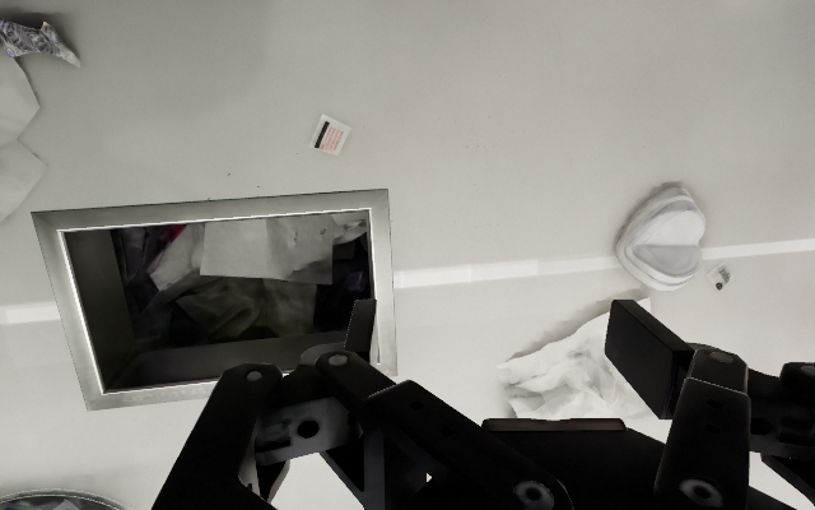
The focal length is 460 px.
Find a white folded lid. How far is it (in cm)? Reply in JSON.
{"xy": [644, 251], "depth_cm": 44.0}
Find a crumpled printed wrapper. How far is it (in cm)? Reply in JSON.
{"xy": [36, 41], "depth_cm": 32.2}
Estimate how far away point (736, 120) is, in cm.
43.0
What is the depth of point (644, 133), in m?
0.421
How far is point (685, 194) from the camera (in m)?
0.426
